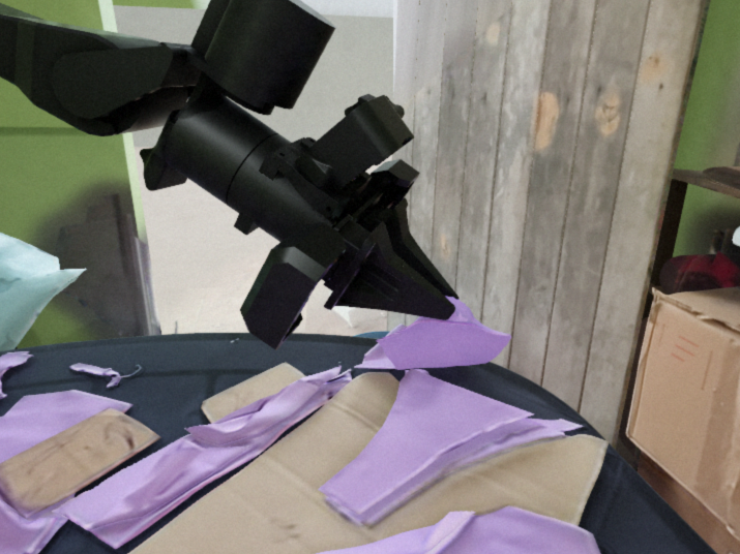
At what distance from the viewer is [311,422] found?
0.365 m

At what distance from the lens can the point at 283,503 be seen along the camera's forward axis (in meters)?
0.305

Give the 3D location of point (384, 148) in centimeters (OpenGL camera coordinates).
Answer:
(0.9, 7.0, -27.3)

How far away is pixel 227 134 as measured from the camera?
12.08 inches

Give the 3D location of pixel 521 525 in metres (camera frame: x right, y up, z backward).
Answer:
(0.080, -0.131, -0.264)

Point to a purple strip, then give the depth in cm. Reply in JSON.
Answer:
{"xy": [171, 472], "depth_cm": 33.3}

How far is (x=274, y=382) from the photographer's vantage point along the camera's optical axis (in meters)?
0.417

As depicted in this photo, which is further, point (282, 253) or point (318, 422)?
point (318, 422)

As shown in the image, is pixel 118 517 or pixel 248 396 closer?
pixel 118 517

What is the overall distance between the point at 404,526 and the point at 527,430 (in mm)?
116

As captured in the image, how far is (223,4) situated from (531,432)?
33.2 cm

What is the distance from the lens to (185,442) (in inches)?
14.06

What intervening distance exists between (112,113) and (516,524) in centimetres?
32.4

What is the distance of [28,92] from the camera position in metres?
0.312

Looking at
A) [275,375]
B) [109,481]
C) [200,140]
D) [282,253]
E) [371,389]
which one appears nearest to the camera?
[282,253]

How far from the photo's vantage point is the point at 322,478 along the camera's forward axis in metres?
0.325

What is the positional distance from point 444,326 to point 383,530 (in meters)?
0.129

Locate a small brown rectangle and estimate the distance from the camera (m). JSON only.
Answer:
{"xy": [46, 480], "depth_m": 0.332}

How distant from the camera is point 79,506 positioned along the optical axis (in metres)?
0.316
